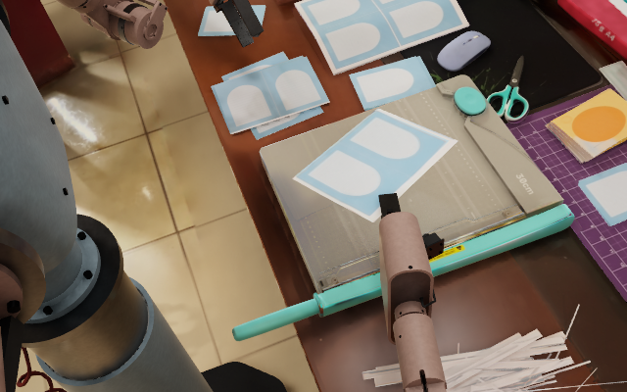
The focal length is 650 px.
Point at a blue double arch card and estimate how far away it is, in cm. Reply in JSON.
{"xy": [296, 87], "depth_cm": 126.2}
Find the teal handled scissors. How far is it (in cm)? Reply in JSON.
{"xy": [502, 94], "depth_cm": 118.8}
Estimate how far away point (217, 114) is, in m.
1.249
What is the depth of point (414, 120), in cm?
113.7
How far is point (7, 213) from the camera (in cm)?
52.1
